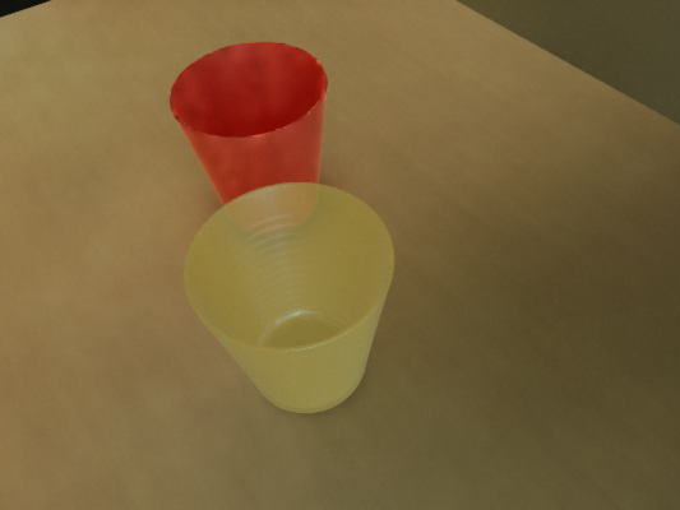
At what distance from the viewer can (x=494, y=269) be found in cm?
29.5

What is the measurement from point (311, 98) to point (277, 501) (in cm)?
19.5

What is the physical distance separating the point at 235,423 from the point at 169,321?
2.67 inches

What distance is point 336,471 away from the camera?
0.772 ft

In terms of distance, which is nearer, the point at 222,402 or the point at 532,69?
the point at 222,402

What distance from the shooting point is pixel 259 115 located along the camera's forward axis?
1.039 ft

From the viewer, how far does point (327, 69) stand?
1.350ft

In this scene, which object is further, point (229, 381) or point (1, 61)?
point (1, 61)

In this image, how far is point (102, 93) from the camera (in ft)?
1.339

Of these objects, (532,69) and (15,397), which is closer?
(15,397)

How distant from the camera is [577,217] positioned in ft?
1.030

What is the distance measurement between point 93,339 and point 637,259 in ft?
0.928

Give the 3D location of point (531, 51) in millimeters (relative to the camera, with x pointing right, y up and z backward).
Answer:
(139, 148, -411)

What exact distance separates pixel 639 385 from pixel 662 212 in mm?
110

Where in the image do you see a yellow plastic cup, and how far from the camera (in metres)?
[262, 268], 0.249 metres

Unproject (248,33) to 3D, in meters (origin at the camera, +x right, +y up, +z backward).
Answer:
(-0.074, 0.179, -0.447)

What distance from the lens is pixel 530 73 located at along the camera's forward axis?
395 mm

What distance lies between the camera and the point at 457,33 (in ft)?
1.412

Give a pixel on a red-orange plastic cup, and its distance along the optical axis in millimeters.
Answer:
[249,97], 308 millimeters
